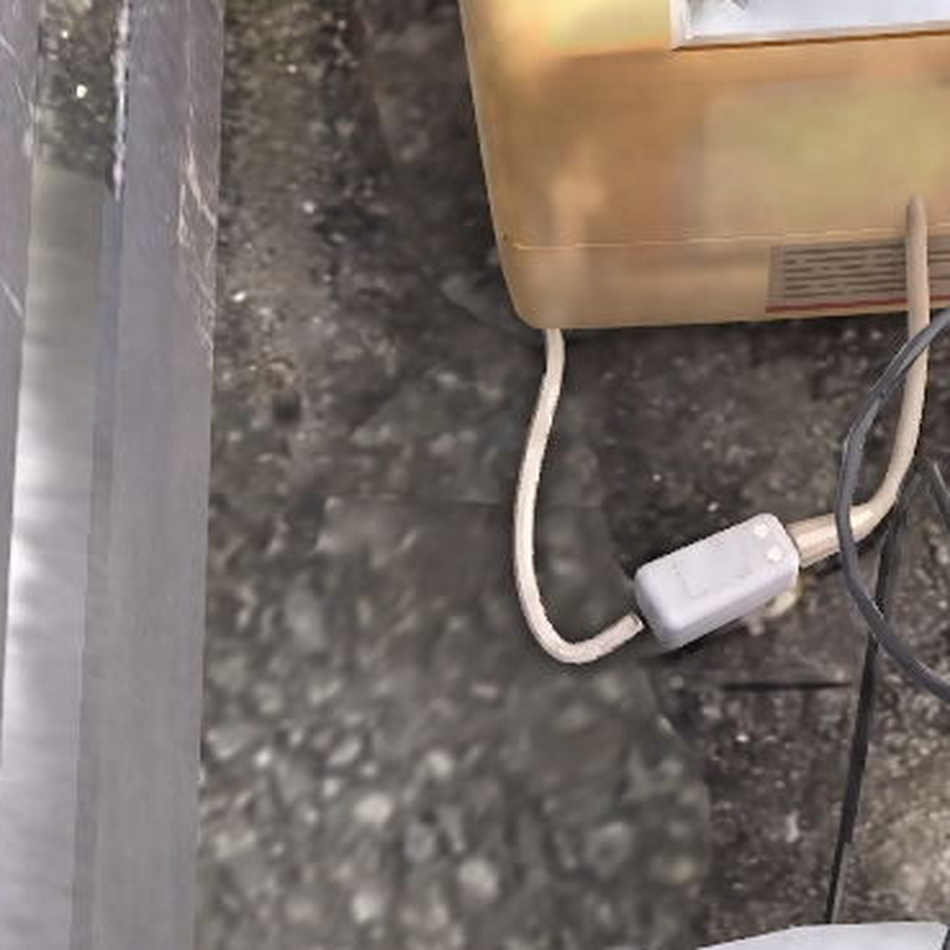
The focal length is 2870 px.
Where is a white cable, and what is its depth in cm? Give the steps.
Position in the image: (730, 602)
Endpoints: (721, 531), (758, 605)
Size in the image = sqrt((758 - 721)^2 + (605 - 531)^2) = 83 px
Real size: about 4.2 cm
Distance from the camera = focal length * real size / size in the image = 2870 * 4.2 / 83 = 145.2 cm
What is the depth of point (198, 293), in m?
1.42
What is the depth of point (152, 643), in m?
1.29
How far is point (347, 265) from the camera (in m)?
1.46
